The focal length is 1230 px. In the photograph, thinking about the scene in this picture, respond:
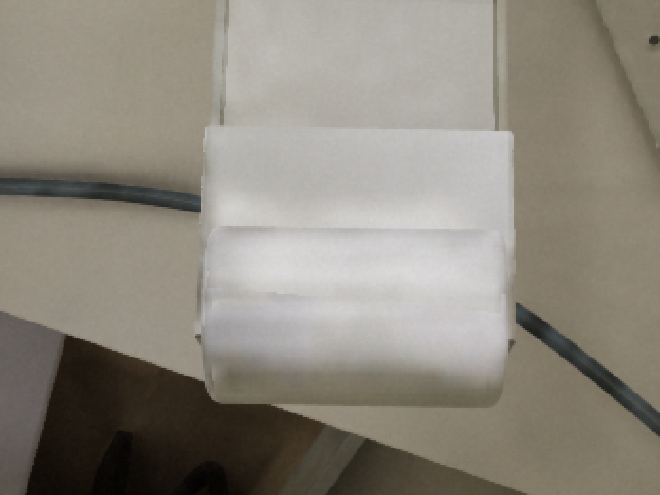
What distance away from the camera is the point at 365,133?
139mm

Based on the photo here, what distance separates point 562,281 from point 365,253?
0.522 m

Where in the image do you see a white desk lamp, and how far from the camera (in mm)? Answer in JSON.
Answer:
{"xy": [406, 167], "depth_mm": 138}

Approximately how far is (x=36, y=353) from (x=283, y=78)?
4.451ft

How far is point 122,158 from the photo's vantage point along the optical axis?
1.962 feet

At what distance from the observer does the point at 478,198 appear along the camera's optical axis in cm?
13.6

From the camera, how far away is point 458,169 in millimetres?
137

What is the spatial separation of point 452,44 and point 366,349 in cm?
3.8

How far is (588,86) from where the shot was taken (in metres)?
0.564

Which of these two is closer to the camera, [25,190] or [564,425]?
[25,190]

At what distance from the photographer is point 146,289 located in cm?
65.2

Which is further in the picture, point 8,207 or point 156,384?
point 156,384

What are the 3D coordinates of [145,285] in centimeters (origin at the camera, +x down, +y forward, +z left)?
(2.0, 65.1, 9.8)

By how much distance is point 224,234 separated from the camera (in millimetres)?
134

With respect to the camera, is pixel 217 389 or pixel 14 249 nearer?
pixel 217 389

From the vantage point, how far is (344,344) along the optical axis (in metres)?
0.130

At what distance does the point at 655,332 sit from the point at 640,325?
0.011m

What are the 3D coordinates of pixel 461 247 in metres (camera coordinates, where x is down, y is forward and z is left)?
(0.000, 0.132, -0.014)
